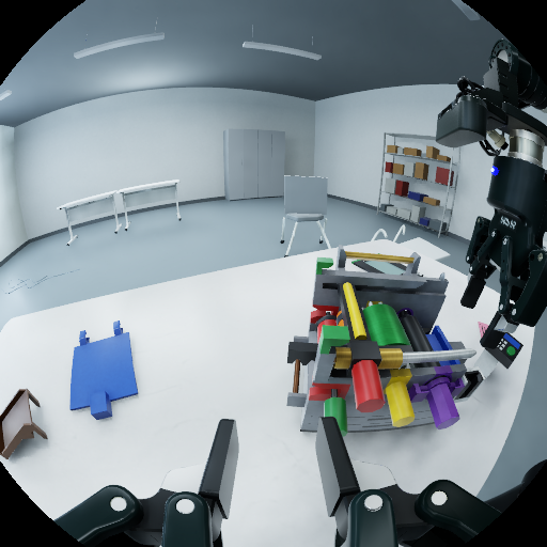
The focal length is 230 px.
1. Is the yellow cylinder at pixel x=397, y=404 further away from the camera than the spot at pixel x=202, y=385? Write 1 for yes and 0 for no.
0
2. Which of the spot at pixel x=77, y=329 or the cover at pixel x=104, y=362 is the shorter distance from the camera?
the cover at pixel x=104, y=362
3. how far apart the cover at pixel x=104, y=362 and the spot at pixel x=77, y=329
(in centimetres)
13.8 cm
